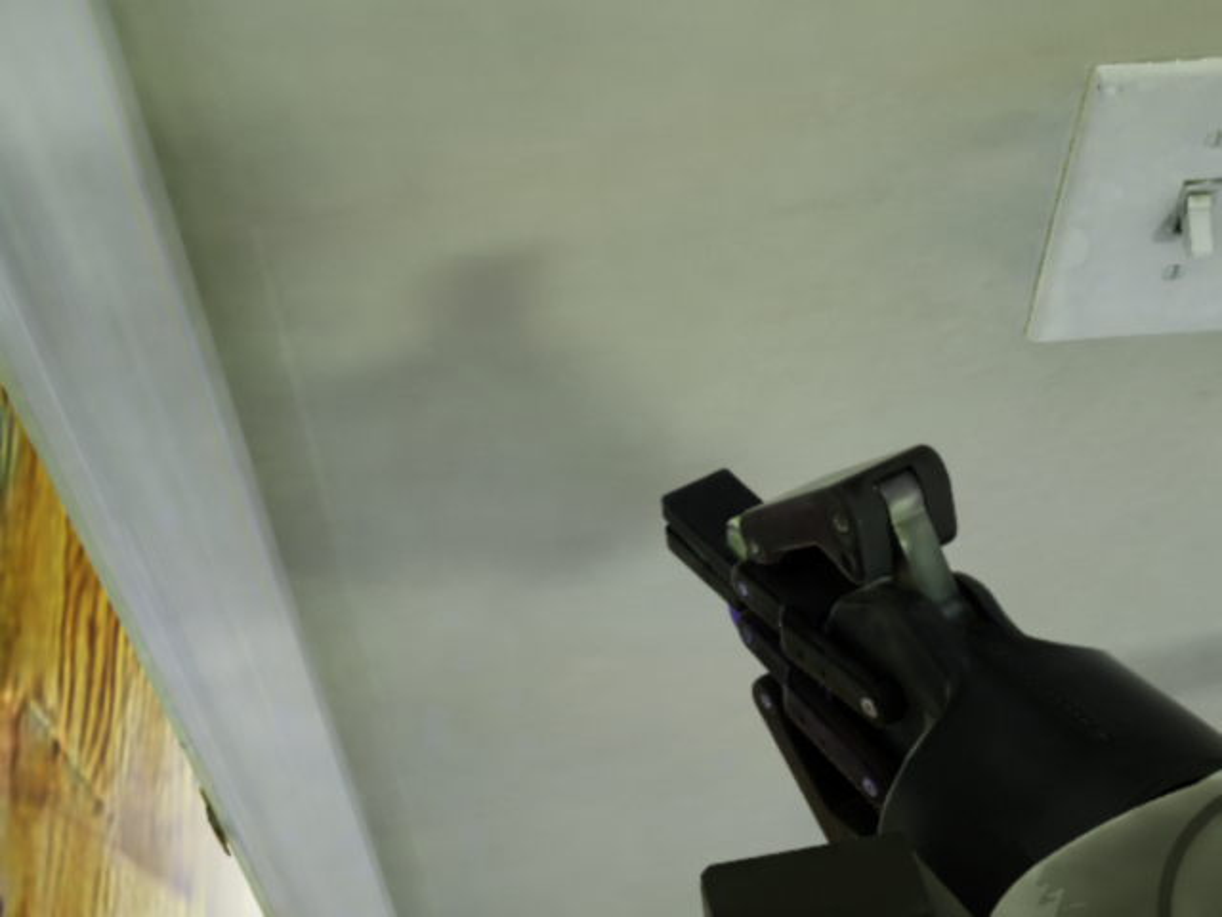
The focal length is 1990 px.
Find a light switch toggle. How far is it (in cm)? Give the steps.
Position in the image: (1190, 218)
Edge pixels: (1194, 195), (1197, 257)
Size in pixels = √((1197 - 1194)² + (257 - 195)²) = 62 px
Real size ≈ 1.8 cm
Depth = focal length × real size / size in pixels = 1990 × 1.8 / 62 = 57.8 cm
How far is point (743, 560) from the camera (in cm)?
49.9
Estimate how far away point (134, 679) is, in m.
1.961
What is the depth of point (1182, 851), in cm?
24.3
